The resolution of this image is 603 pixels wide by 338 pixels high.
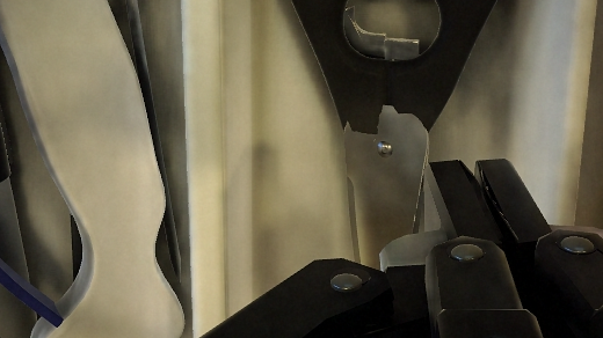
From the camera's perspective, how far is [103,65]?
0.775 feet

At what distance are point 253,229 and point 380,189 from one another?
4.2 cm

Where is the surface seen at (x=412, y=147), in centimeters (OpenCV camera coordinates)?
(3.2, -0.6, 25.0)

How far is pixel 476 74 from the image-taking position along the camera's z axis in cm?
25.8

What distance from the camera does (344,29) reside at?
24.8cm

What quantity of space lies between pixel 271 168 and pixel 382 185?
0.035 metres

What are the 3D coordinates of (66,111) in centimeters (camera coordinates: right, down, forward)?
(-6.4, -1.6, 23.5)

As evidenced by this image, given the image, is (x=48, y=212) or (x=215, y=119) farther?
(x=48, y=212)

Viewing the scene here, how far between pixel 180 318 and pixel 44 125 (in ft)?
0.240

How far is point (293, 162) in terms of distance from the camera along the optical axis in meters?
0.265

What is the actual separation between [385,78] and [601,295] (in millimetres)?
142

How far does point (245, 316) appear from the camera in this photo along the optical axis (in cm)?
11.2

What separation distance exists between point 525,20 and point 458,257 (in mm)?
138

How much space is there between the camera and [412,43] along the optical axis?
243mm

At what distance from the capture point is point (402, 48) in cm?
24.4

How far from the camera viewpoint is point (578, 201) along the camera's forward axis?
26.9 centimetres

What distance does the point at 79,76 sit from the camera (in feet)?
0.769

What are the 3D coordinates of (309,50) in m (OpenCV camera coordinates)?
(0.002, -0.036, 0.256)

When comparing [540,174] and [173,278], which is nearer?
[540,174]

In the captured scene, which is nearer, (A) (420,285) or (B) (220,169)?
(A) (420,285)

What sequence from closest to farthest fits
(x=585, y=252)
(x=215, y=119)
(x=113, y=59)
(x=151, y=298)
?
(x=585, y=252), (x=215, y=119), (x=113, y=59), (x=151, y=298)

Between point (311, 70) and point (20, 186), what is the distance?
0.319 feet

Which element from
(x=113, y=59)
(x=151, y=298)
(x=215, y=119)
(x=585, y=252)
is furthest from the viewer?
(x=151, y=298)
